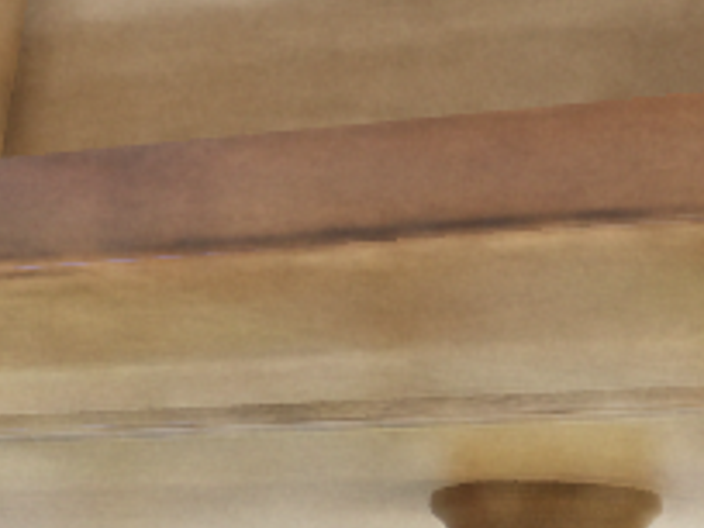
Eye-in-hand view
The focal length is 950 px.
* **the spot at pixel column 484, row 81 depth from viewpoint:** 242 mm
* **the spot at pixel column 112, row 125 depth from viewpoint:** 278 mm
* **the spot at pixel column 519, row 498 depth from viewpoint:** 119 mm
* **the spot at pixel column 39, row 125 depth from viewpoint:** 287 mm
* **the spot at pixel column 350, row 205 depth from viewpoint:** 74 mm
